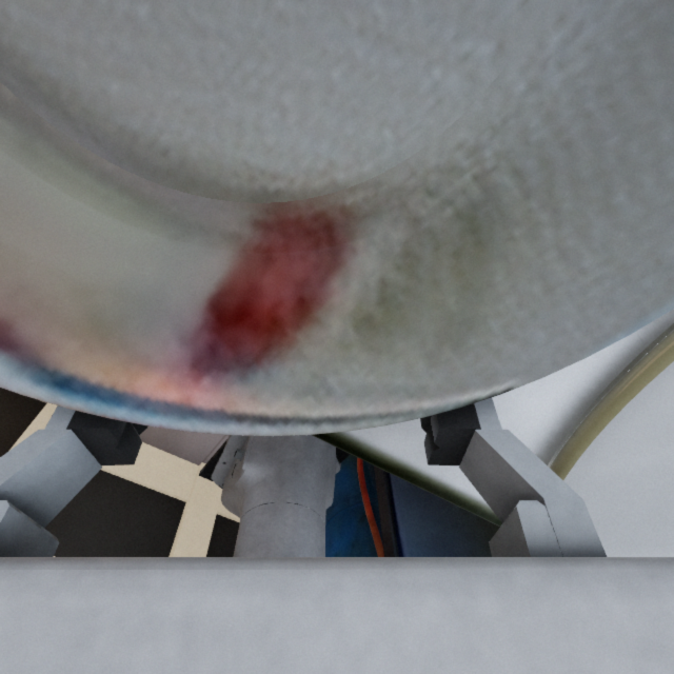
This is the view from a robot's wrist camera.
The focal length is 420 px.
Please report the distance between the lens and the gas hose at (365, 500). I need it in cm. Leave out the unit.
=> 86.9
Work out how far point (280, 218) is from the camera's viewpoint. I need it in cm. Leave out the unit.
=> 8.7
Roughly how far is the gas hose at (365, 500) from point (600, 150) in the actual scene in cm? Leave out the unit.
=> 87.9
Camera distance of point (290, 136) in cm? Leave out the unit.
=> 7.8
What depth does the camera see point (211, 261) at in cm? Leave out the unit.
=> 8.9
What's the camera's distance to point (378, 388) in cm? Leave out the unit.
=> 9.2
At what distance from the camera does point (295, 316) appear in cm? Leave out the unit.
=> 9.0
